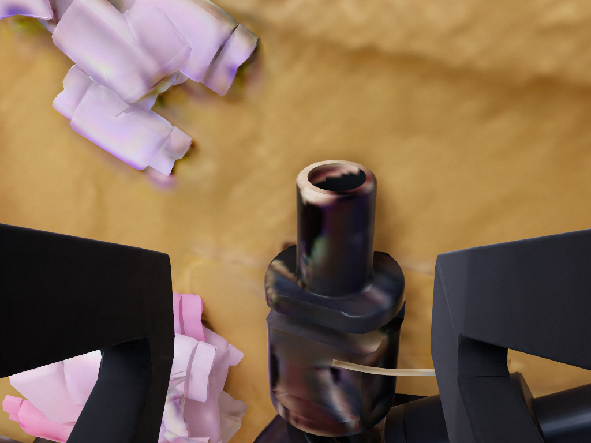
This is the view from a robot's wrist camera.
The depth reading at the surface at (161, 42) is 11.3 centimetres.
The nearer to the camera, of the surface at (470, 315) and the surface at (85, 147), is the surface at (470, 315).
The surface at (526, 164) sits 12.1 centimetres from the camera.
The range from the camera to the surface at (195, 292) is 15.1 centimetres.
